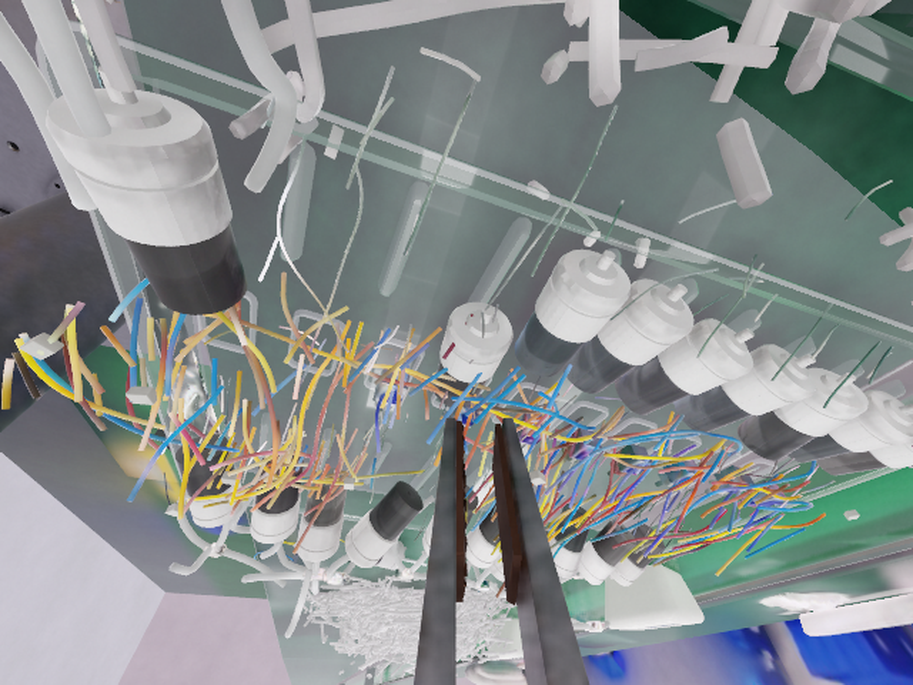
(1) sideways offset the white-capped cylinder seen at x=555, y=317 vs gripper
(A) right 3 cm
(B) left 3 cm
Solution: A
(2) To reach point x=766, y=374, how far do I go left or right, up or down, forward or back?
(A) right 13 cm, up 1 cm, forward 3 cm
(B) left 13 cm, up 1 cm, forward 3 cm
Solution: A
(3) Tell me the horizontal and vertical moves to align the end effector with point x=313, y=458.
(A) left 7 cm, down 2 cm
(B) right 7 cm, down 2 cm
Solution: A
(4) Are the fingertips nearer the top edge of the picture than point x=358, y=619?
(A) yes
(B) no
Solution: A
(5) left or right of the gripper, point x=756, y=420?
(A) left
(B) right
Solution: B
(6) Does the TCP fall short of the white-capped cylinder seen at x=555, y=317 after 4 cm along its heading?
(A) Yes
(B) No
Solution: B
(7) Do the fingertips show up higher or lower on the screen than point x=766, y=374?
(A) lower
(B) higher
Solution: A
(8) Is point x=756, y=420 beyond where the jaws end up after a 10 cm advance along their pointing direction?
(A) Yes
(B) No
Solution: B
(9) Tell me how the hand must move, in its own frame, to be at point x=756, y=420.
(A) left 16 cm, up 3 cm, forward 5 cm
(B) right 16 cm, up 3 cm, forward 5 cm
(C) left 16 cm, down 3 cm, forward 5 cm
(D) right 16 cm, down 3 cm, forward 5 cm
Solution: D
